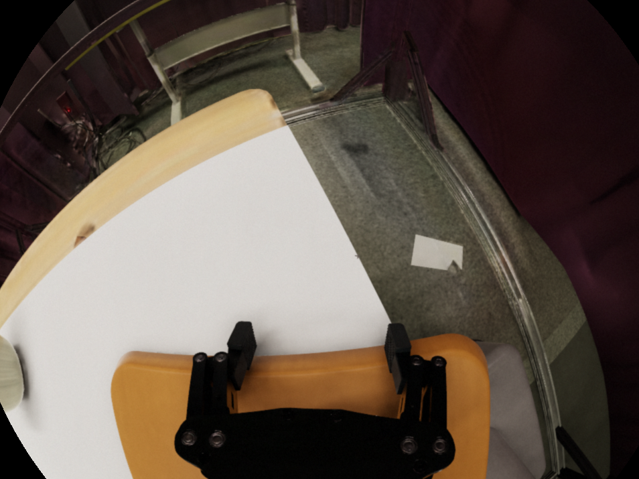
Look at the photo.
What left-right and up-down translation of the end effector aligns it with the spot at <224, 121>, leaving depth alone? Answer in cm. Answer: left by 9.8 centimeters and up by 12.6 centimeters
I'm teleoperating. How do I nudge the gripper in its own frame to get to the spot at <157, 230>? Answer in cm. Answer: left by 12.2 centimeters, up by 4.4 centimeters and forward by 5.3 centimeters
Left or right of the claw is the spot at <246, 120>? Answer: left
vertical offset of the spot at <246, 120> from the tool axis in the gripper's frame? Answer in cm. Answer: up by 12.3 centimeters
